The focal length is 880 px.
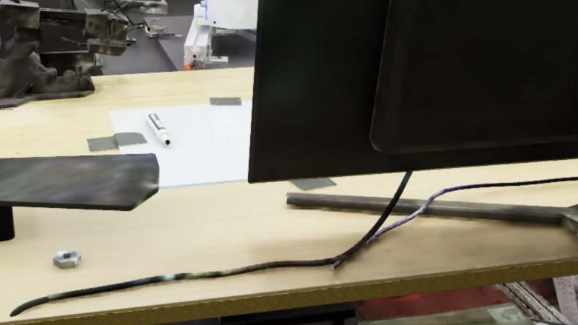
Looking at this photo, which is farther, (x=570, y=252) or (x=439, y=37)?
(x=570, y=252)

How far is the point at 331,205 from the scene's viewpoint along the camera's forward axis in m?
1.010

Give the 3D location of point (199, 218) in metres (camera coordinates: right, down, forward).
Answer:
(-0.100, 0.063, 0.986)

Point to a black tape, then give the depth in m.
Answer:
(121, 140), 1.194 m

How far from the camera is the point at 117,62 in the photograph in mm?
1728

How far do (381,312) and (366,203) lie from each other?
1.278 meters

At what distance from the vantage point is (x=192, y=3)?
224.3 centimetres

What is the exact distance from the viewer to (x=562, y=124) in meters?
0.896

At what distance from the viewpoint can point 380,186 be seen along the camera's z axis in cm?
108.2

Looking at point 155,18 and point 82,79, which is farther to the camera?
point 155,18

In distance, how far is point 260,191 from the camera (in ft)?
3.480

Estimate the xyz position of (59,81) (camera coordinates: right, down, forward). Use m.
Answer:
(-0.362, -0.129, 1.375)

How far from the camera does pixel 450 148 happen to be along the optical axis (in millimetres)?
885

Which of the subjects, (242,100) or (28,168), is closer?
(28,168)

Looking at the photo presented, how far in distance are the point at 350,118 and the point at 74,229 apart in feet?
1.065

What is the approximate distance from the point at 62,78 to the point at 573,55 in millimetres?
826

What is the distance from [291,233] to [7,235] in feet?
0.994

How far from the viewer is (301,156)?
90.0 centimetres
